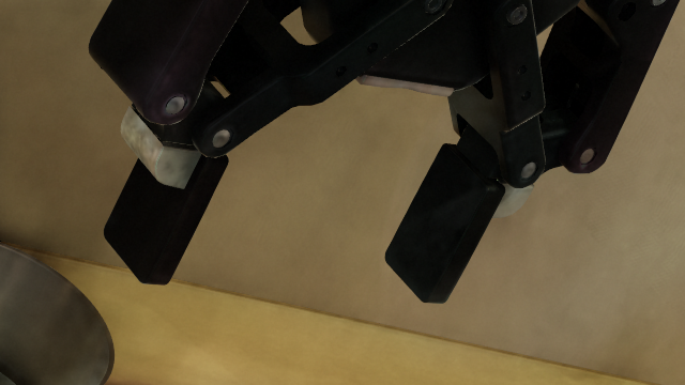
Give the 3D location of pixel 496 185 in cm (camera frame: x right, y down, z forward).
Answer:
(3.9, -0.2, 65.2)

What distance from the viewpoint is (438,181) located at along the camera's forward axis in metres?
0.66

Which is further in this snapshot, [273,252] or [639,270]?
[639,270]

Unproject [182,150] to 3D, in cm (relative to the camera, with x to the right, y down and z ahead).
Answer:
(-3.6, -1.0, 58.6)

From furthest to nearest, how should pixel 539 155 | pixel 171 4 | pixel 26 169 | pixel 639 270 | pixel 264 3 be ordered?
pixel 639 270 > pixel 26 169 > pixel 539 155 > pixel 264 3 > pixel 171 4

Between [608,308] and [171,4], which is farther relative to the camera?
[608,308]

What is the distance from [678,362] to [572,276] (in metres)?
0.07

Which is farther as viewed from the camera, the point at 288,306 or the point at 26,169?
the point at 288,306

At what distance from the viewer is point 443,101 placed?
34.75 inches

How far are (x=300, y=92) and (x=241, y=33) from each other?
2.4 cm

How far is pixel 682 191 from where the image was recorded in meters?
0.94

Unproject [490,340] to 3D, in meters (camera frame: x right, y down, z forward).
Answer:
(0.054, 0.054, 0.937)

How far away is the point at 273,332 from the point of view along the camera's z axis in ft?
2.94

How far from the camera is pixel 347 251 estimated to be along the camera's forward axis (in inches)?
35.23

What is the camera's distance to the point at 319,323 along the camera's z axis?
0.90m

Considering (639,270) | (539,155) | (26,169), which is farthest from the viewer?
(639,270)

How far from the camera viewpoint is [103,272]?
85.7 centimetres

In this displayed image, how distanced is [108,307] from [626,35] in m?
0.28

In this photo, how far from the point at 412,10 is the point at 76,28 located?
0.25 m

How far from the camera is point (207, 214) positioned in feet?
2.84

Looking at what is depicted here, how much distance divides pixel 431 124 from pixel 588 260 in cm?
9.3

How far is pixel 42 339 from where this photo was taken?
2.731ft

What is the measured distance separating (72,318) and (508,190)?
0.702 ft
